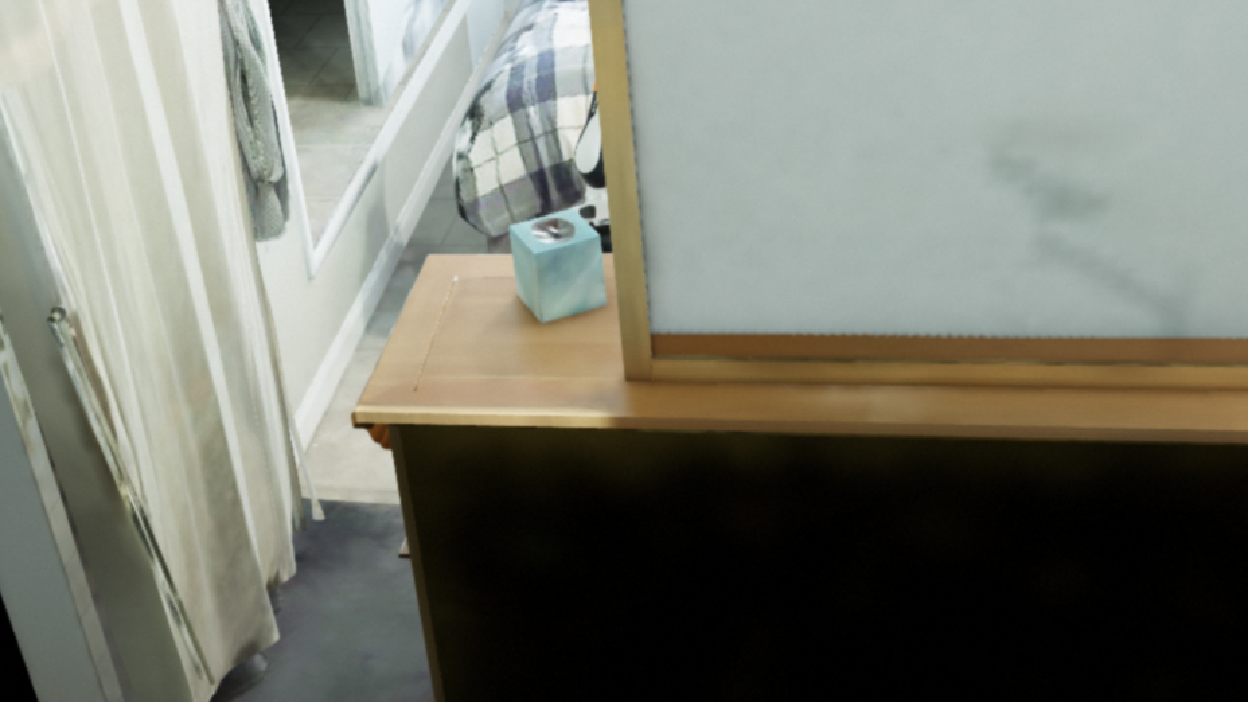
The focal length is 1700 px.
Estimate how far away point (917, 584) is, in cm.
252.2
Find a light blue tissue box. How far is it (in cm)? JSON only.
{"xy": [543, 254], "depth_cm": 263.3}
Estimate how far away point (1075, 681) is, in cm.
256.1
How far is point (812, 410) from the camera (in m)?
2.409
